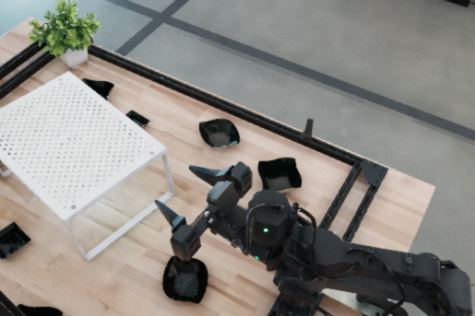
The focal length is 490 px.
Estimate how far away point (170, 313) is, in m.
0.907
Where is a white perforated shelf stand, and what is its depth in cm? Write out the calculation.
Pixel: (111, 185)
Opposite edges: (38, 197), (122, 113)
Apparent span = sqrt((122 - 38)^2 + (197 - 113)^2) = 119 px
True span: about 23.5 cm
Depth = focal length * true span / apparent span = 490 * 23.5 / 119 = 96.8 cm
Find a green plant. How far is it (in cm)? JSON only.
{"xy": [69, 35], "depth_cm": 119.7}
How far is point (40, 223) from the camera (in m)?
1.008
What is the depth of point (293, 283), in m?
0.780
